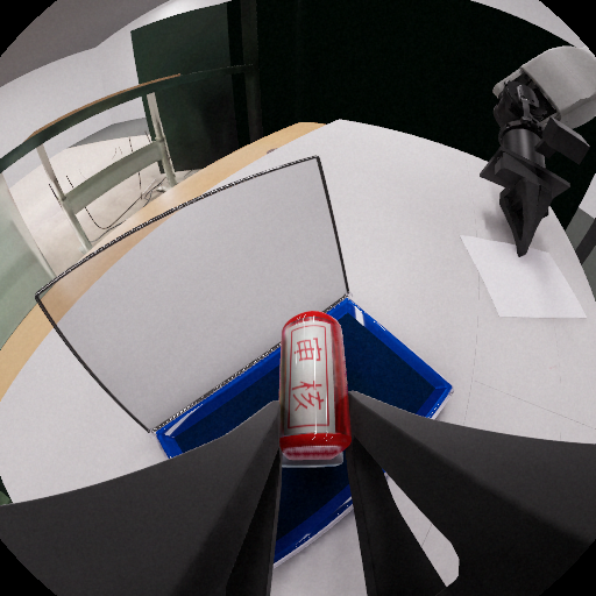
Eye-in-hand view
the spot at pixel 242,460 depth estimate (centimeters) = 3.0
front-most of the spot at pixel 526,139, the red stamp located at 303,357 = red stamp located at 303,357
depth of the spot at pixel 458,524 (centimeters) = 1.6
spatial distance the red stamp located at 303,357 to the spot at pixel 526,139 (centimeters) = 34.7
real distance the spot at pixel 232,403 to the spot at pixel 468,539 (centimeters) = 11.9
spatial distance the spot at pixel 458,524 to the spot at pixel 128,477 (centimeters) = 3.5
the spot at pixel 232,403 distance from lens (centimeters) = 11.9
